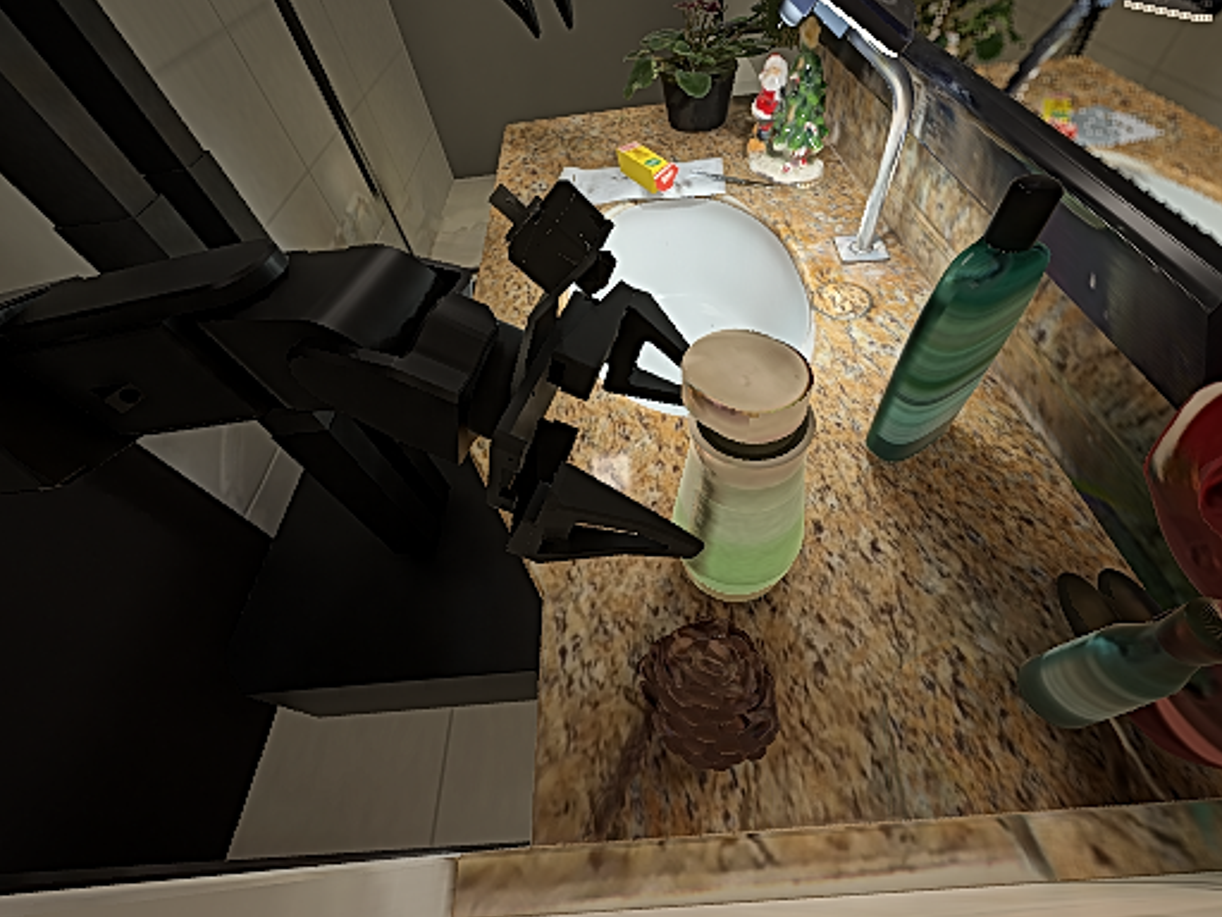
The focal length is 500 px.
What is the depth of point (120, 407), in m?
0.255
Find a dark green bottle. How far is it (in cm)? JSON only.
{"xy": [974, 335], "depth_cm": 27.0}
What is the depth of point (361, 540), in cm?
96.6
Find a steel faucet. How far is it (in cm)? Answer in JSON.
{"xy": [865, 239], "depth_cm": 50.7}
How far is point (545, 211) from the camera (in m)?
0.156
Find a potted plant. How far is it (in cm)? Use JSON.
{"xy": [693, 111], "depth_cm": 70.7}
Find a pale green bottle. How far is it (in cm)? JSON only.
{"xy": [741, 552], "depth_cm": 25.5}
